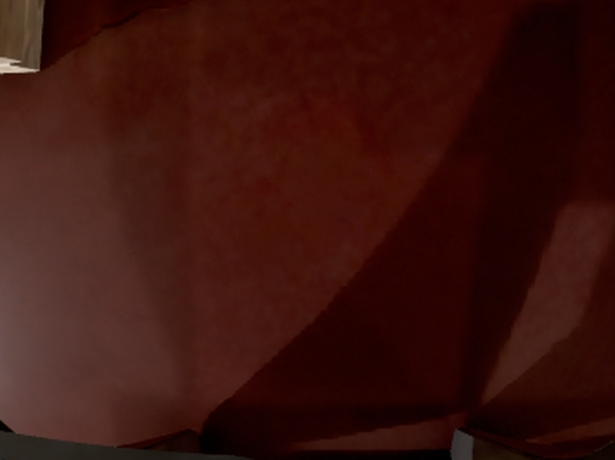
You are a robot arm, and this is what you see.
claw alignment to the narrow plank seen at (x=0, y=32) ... left 7.6 cm and up 11.6 cm
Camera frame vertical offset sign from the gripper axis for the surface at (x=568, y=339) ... up
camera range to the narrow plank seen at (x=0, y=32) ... 11.3 cm
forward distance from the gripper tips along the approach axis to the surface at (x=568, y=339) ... 1.1 cm
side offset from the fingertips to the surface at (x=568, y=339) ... right 7.1 cm
